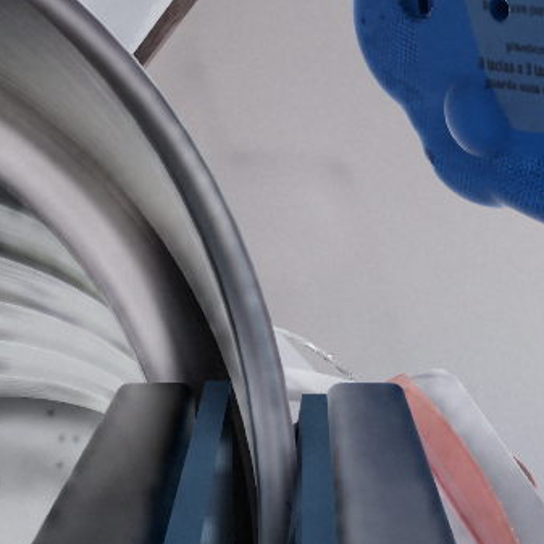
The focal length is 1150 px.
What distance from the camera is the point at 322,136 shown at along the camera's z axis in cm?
163.0

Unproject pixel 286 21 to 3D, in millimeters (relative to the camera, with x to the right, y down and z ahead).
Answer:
(21, -350, 1614)

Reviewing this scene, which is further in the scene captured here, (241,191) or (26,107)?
(241,191)

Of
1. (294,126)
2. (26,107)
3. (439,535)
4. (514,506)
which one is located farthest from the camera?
(294,126)

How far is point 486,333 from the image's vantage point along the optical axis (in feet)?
5.217

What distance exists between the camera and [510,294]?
1563 mm

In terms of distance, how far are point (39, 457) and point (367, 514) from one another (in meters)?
0.187

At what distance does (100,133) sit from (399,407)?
0.039 metres

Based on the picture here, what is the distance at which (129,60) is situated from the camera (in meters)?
0.090

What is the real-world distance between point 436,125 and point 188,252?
0.195m

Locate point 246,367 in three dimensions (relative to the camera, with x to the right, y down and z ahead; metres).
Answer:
(-0.002, 0.007, 0.080)

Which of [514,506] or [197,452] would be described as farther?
[514,506]

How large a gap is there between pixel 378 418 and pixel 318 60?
1.556m

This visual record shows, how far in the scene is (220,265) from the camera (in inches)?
3.27

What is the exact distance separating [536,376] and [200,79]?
64.6 cm

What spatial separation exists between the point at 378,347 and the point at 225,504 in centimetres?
159.5

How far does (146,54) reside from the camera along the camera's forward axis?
5.524ft

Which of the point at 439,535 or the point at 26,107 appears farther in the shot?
the point at 26,107

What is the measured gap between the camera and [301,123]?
5.379 ft

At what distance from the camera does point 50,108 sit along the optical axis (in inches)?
4.41

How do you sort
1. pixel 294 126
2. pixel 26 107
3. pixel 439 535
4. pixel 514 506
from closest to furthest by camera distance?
1. pixel 439 535
2. pixel 26 107
3. pixel 514 506
4. pixel 294 126

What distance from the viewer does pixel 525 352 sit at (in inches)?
61.90

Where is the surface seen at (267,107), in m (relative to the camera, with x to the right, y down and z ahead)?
(-0.007, -0.237, 1.657)
